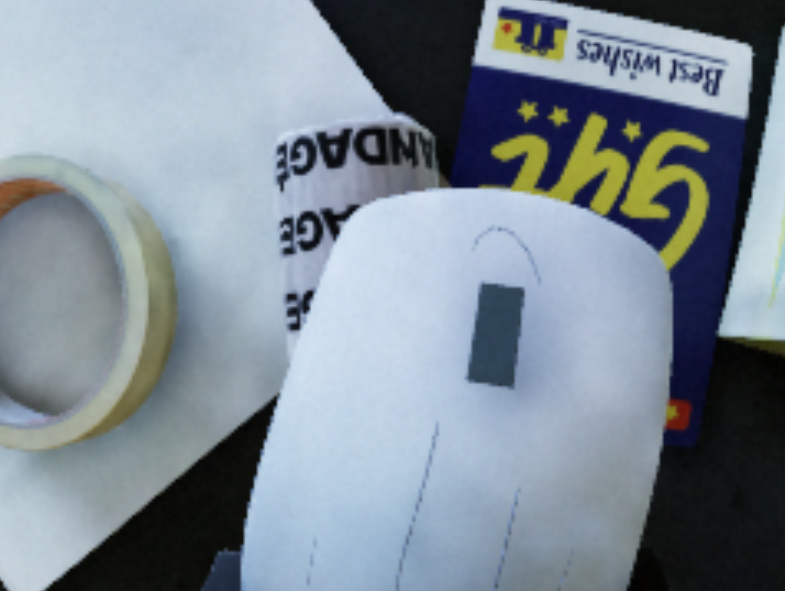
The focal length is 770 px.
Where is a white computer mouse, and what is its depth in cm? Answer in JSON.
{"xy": [470, 440], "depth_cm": 10.0}
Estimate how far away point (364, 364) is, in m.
0.107
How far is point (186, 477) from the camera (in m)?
0.231
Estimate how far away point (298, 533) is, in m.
0.101
